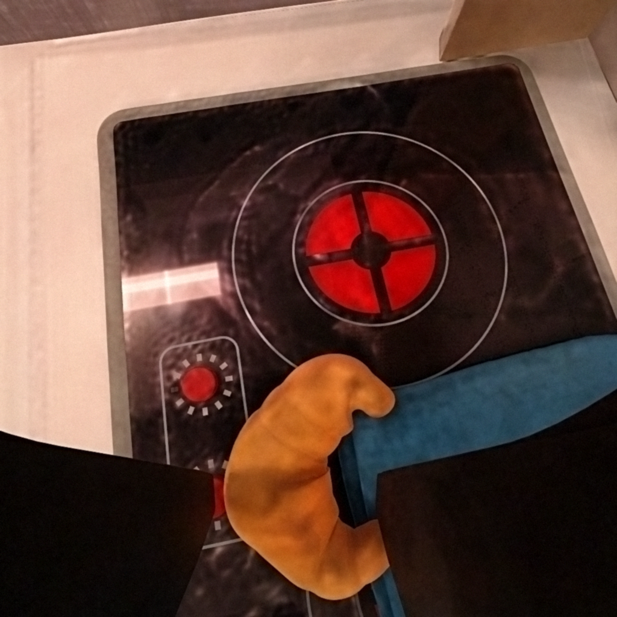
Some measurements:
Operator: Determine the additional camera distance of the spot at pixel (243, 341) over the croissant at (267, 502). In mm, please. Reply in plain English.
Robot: The spot at pixel (243, 341) is more remote from the camera than the croissant at (267, 502) by 36 mm.
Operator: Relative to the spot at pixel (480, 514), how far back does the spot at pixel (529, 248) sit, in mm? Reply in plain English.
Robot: Depth-wise, the spot at pixel (529, 248) exceeds the spot at pixel (480, 514) by 88 mm.
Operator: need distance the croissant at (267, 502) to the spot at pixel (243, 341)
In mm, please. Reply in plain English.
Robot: distance from the croissant at (267, 502) to the spot at pixel (243, 341) is roughly 53 mm
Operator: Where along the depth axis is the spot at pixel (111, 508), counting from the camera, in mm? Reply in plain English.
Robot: The depth at the spot at pixel (111, 508) is 43 mm.
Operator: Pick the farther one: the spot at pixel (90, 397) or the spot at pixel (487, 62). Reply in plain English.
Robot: Out of the spot at pixel (90, 397) and the spot at pixel (487, 62), the one further from the camera is the spot at pixel (487, 62).
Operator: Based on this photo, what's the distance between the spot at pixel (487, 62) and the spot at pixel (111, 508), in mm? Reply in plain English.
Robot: The segment joining the spot at pixel (487, 62) and the spot at pixel (111, 508) has a length of 202 mm.
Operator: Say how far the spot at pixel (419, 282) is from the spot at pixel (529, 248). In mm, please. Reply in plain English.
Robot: In the real scene, the spot at pixel (419, 282) and the spot at pixel (529, 248) are separated by 47 mm, point to point.
